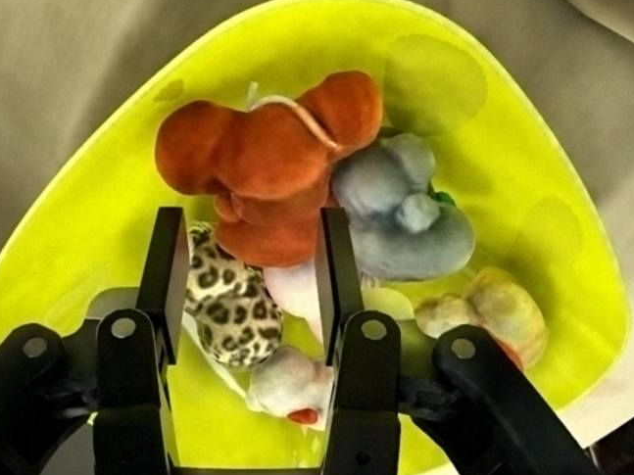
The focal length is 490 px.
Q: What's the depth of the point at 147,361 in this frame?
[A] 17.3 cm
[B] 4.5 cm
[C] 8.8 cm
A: [C] 8.8 cm
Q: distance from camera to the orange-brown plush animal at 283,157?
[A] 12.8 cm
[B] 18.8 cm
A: [A] 12.8 cm
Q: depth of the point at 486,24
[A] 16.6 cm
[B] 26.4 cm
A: [A] 16.6 cm
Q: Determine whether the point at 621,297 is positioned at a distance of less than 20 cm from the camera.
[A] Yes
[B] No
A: [A] Yes
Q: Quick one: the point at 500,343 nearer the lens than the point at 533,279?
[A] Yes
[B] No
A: [A] Yes
